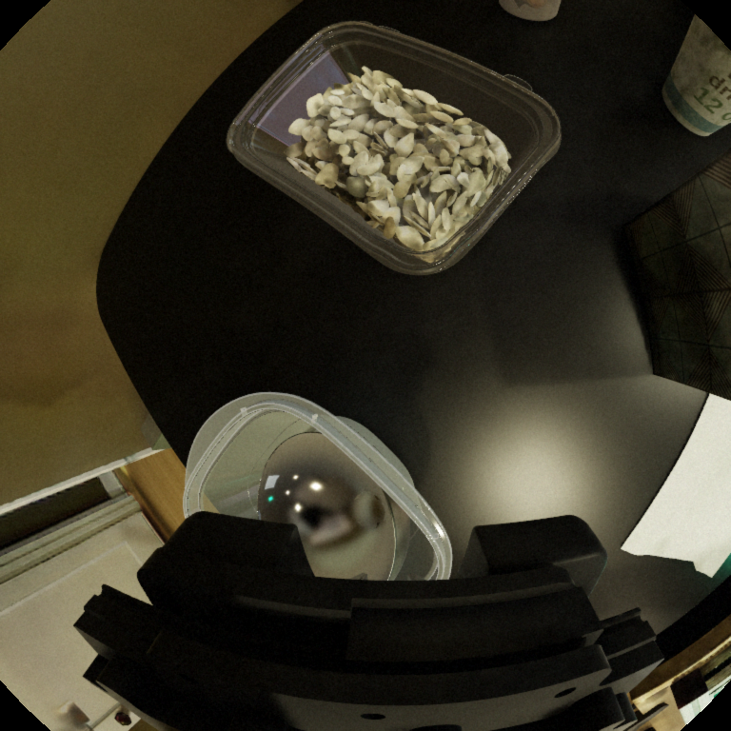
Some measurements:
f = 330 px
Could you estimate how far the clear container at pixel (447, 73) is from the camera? Approximately 0.146 m.
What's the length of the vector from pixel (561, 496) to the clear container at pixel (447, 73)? Approximately 0.300 m.
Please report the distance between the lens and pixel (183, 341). Approximately 0.291 m.
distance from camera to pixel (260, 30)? Approximately 0.231 m.
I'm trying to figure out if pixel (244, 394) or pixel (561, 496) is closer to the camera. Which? Pixel (561, 496).
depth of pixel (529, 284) Approximately 0.199 m.
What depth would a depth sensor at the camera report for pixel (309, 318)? Approximately 0.248 m.
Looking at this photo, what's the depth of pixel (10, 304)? Approximately 0.249 m.
